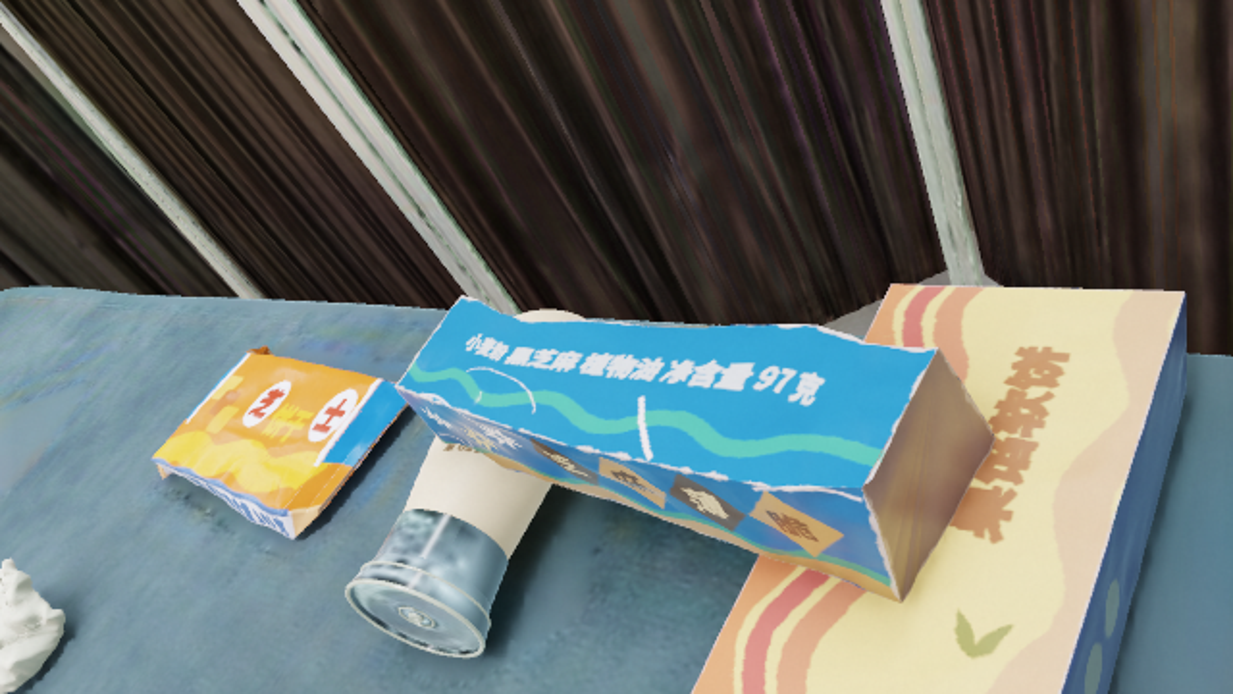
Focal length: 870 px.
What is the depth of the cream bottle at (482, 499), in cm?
36.6
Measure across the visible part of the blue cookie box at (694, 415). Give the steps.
True span ≈ 6.7 cm
Endpoints: (659, 518), (725, 326)
Span in pixels = √((725 - 659)² + (518 - 326)²) = 203 px
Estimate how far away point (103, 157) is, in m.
1.099
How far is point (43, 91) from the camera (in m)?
1.038
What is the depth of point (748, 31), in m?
0.829
